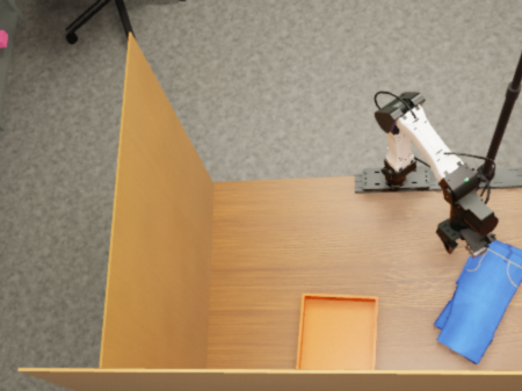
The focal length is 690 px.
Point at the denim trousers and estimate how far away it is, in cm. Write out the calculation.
Position in the image: (463, 317)
Endpoints: (456, 283), (505, 310)
Apparent size = √((505 - 456)² + (310 - 283)²) = 56 px
True size ≈ 15.4 cm
Distance from the camera = focal length × true size / apparent size = 690 × 15.4 / 56 = 189.8 cm
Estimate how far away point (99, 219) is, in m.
3.12
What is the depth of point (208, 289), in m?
2.10
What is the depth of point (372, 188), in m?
2.08
